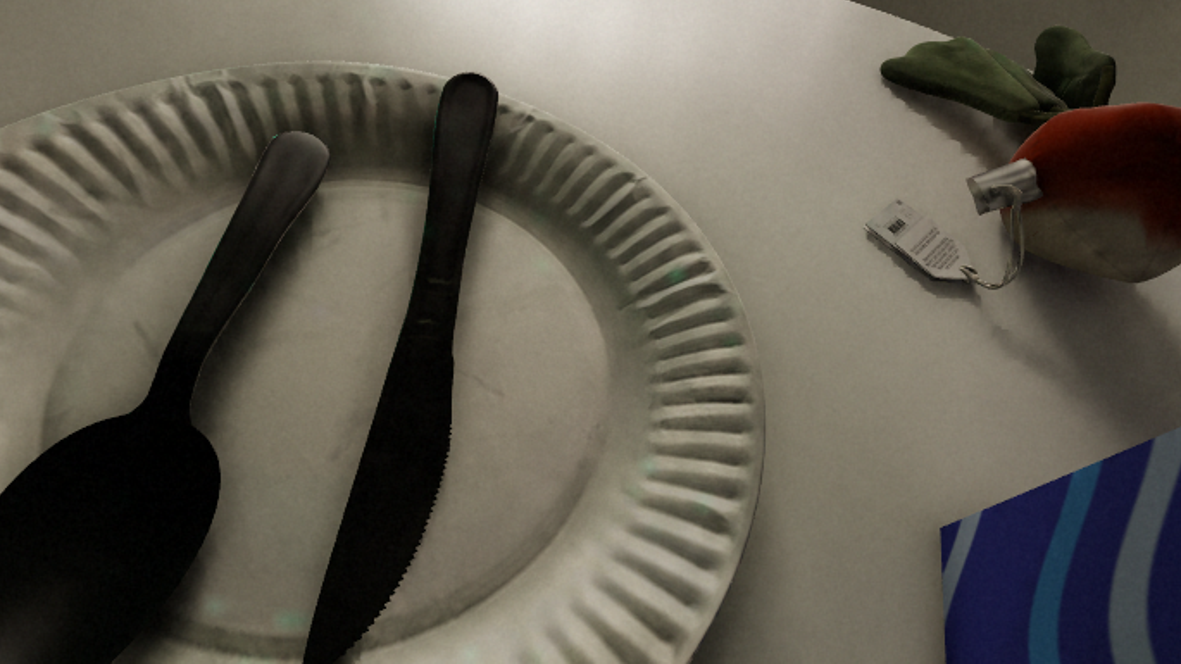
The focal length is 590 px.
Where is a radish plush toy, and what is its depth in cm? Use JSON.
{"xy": [1071, 207], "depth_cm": 23.1}
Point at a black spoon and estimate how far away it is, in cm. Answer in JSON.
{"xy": [128, 502], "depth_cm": 13.0}
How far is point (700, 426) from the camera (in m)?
0.16
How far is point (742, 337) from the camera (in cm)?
17.3
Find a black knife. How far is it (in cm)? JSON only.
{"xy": [459, 159], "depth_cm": 19.9}
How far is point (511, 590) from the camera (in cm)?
13.9
